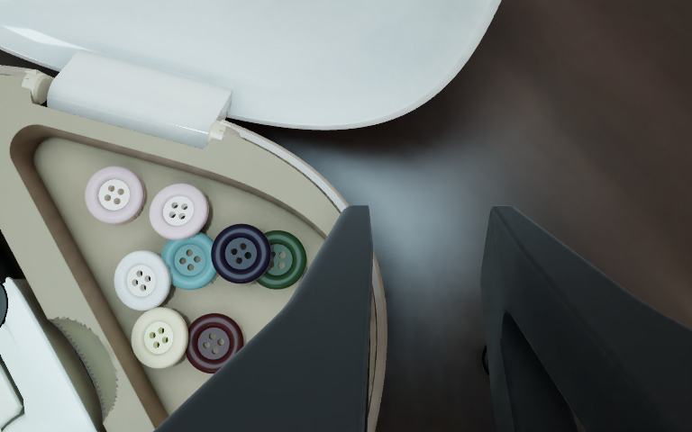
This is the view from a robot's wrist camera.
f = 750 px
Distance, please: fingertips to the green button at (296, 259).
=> 0.041 m
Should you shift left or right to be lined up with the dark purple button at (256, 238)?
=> left
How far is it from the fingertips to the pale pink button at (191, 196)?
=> 0.054 m
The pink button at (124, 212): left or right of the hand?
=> left
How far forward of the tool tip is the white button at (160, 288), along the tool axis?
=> 0.019 m
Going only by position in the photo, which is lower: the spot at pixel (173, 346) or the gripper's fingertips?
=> the spot at pixel (173, 346)
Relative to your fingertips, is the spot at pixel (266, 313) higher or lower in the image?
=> lower
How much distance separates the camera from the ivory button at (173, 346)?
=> 0.136 m
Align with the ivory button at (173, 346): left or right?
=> left
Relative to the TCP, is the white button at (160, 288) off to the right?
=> no
